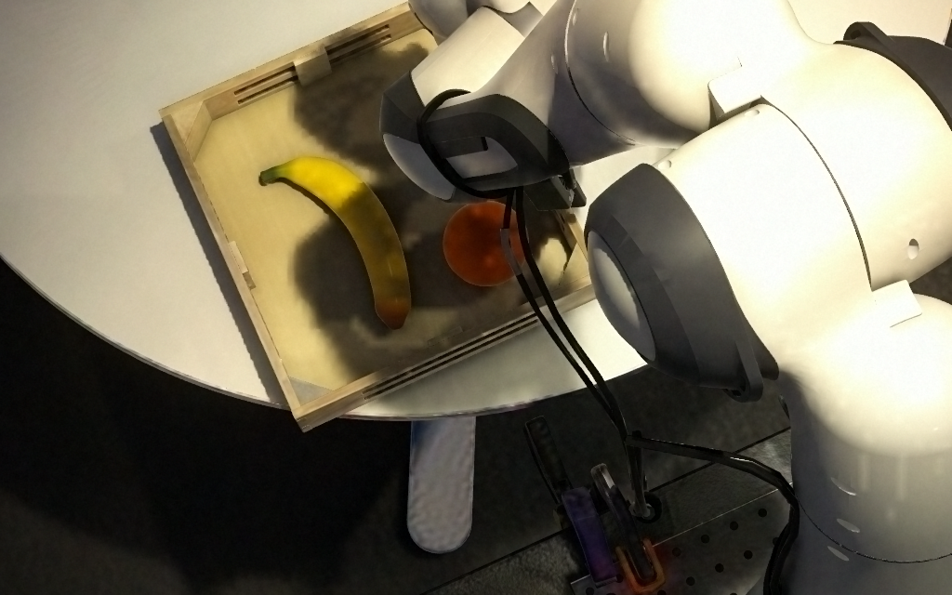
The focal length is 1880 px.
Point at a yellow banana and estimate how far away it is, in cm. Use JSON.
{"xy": [373, 239], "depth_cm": 158.3}
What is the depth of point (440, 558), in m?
2.291
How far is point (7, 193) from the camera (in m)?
1.651
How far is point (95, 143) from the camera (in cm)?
166.2
